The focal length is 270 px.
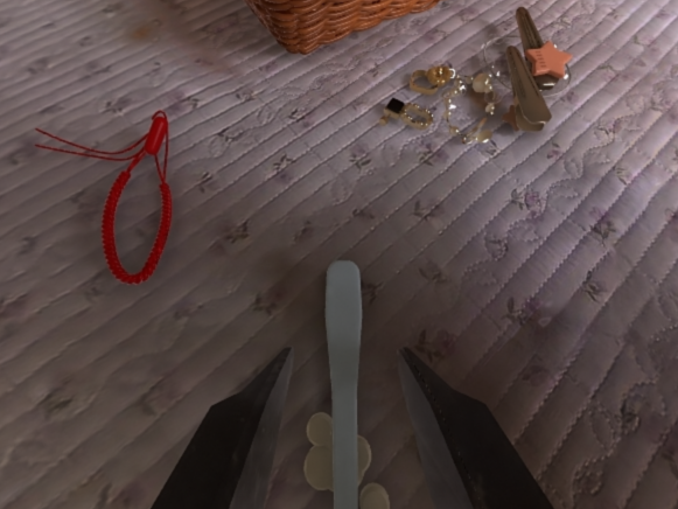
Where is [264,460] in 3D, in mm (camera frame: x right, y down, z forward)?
(-17, 46, 62)

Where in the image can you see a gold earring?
(440,70)

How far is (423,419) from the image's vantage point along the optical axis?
2.65 inches

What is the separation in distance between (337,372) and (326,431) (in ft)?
0.072

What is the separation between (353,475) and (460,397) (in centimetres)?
5.0

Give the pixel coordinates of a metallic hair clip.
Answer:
(530, 107)

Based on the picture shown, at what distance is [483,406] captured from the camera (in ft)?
0.201

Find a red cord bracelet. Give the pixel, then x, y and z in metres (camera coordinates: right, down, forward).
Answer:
(107, 223), at (-0.101, -0.013, 0.119)

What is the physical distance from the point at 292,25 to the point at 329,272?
14.1cm

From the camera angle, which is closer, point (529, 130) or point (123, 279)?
point (123, 279)

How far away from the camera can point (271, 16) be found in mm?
147

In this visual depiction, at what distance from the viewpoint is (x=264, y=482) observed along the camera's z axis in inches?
2.44

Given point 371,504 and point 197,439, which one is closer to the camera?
point 197,439

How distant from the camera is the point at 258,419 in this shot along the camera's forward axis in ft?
0.191

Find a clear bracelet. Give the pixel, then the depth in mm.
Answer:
(483,62), 167 mm

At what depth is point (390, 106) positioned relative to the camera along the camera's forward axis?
152 mm

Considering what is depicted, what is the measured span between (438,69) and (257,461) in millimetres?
204

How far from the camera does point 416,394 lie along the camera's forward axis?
0.241 ft

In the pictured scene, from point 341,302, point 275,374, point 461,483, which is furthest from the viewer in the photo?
point 341,302

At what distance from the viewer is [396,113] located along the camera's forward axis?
153mm

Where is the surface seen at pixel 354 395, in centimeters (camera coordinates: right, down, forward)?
(0.5, 4.8, 9.4)
